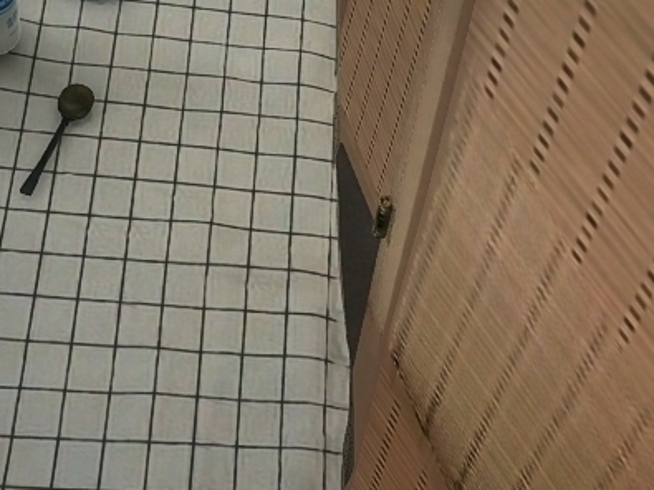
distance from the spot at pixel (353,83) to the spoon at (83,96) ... 36.7 in.
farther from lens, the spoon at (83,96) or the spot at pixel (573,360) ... The spoon at (83,96).
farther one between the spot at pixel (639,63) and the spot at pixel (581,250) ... The spot at pixel (581,250).
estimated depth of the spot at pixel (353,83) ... 89.8 in.
